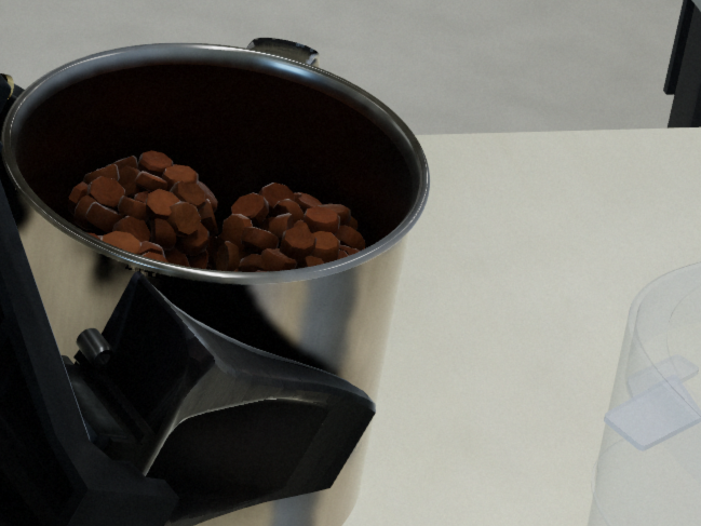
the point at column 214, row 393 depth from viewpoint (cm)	41.6
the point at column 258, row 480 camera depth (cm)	45.7
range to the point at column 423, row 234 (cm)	78.6
